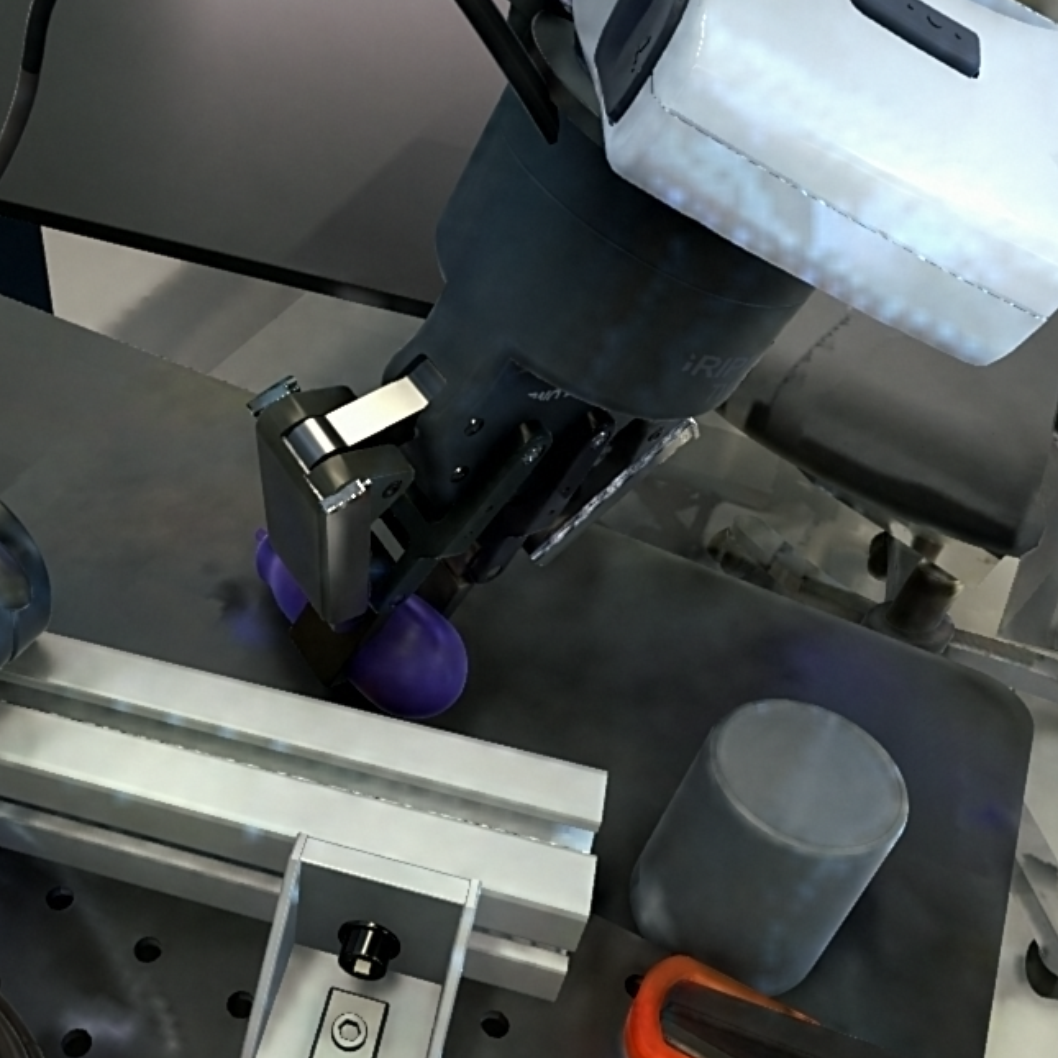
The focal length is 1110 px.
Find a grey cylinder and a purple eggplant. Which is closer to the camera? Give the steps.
Grey cylinder: pixel (755, 880), depth ≈ 24.3 cm
Purple eggplant: pixel (387, 666), depth ≈ 30.1 cm
Depths: 24.3 < 30.1
Closer: grey cylinder
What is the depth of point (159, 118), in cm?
67.0
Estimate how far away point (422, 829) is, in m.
0.24
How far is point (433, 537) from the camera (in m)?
0.27
